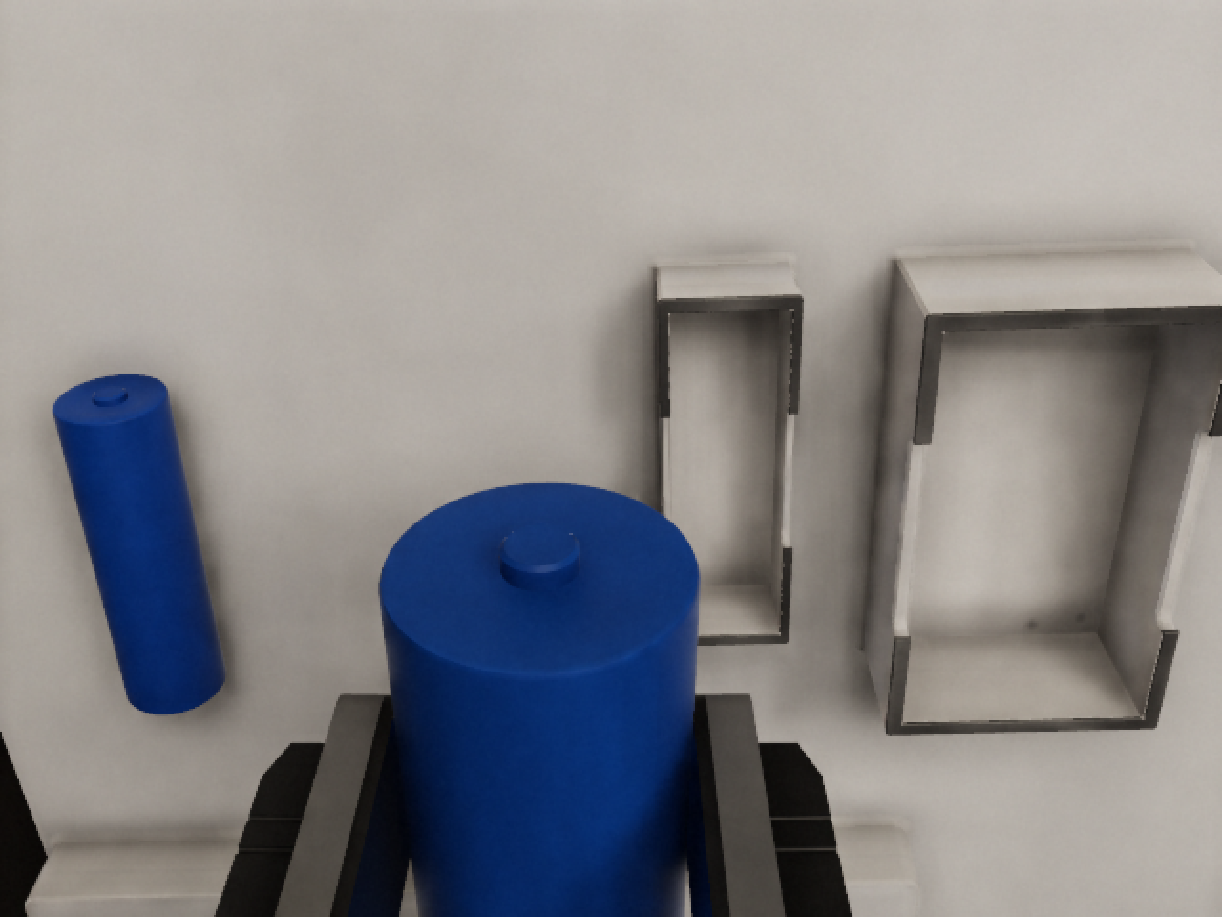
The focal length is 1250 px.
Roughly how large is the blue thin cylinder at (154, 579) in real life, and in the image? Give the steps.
Physical size ≈ 5.2 cm
Edge pixels: (104, 376), (187, 710)
Size in the image = √((187 − 104)² + (710 − 376)²) = 344 px
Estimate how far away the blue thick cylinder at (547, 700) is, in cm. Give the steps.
Physical size ≈ 3.1 cm
Edge pixels: (391, 700), (694, 700)
Size in the image = 694 − 391 = 303 px
Distance = focal length × physical size / size in the image = 1250 × 3.1 / 303 = 12.8 cm
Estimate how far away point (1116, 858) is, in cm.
22.1
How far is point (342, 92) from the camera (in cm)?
15.5
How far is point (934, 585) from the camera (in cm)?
19.1
